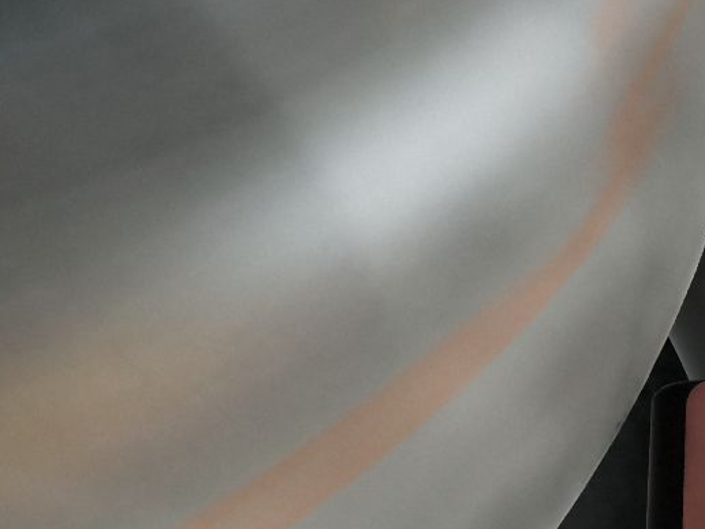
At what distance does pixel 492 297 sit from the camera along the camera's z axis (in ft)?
0.278

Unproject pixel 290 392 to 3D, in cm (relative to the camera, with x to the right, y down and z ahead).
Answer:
(-0.4, 0.9, 7.2)

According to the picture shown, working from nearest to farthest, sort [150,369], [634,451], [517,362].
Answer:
[150,369], [517,362], [634,451]

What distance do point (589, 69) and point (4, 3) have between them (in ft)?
0.177

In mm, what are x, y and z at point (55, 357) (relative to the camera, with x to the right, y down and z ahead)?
(-18, 6, 63)

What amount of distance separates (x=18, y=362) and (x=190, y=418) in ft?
0.038

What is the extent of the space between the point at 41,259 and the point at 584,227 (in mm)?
51

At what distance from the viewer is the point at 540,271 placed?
0.089m

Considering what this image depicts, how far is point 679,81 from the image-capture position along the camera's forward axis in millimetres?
109

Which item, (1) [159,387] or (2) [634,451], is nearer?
(1) [159,387]

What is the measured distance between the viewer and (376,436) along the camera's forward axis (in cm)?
7.7

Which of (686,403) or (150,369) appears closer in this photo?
(150,369)

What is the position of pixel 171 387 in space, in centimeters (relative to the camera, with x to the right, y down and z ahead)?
(-1.2, 0.8, 6.7)

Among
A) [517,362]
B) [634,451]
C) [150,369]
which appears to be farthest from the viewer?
[634,451]

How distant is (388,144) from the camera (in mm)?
80

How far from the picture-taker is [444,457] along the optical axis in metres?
0.082

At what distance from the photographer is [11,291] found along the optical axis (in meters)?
0.063

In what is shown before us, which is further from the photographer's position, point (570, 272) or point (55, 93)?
point (570, 272)

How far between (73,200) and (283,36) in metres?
0.023

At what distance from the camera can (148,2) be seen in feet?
0.249

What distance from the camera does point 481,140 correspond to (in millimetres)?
86
